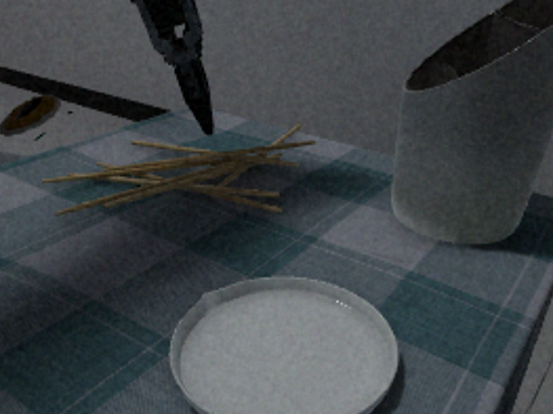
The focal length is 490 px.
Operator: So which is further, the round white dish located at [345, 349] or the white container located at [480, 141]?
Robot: the white container
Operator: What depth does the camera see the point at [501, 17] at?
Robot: Around 0.387 meters.
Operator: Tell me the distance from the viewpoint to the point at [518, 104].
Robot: Looks like 0.324 meters.
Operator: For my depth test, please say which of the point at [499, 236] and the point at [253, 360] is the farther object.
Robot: The farther one is the point at [499, 236].
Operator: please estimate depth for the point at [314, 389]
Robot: Roughly 0.234 meters from the viewpoint.
